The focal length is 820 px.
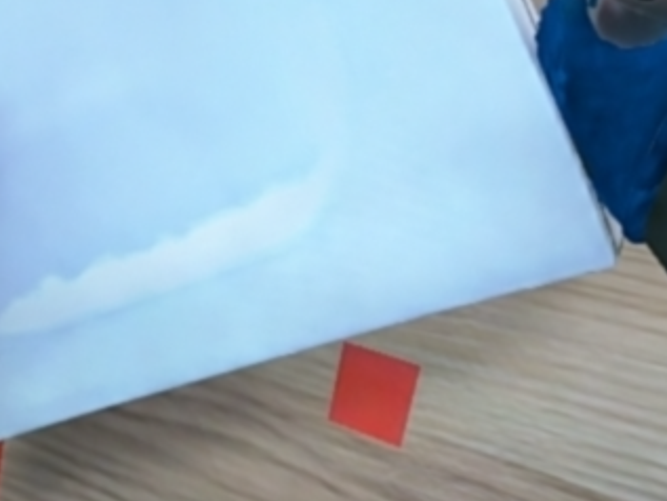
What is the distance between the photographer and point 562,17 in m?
0.108

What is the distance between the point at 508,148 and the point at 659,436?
99 millimetres

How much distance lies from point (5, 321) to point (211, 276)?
0.042 m

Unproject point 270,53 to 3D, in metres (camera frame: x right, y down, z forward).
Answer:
(-0.009, -0.029, 0.118)

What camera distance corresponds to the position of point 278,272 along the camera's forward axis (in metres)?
0.122

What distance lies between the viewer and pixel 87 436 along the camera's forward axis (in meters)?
0.233

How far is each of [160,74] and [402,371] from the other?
0.101 meters

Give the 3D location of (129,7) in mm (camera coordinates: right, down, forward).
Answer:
(-33, -39, 125)

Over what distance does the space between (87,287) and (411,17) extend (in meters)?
0.068

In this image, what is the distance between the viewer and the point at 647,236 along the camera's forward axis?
10.8 cm

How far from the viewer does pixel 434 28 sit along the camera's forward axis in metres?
0.109

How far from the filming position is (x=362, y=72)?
0.372ft

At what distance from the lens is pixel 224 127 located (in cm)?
12.2

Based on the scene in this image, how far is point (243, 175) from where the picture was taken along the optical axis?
12.2cm

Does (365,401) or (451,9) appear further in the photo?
(365,401)
